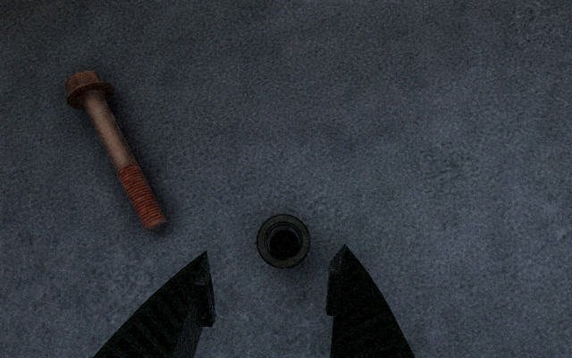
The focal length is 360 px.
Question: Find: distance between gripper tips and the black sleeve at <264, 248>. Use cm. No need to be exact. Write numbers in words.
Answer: one centimetre

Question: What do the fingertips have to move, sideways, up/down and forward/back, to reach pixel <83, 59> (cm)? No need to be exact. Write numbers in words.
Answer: ten centimetres left / five centimetres up / ten centimetres forward

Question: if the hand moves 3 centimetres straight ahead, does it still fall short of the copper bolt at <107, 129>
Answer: yes

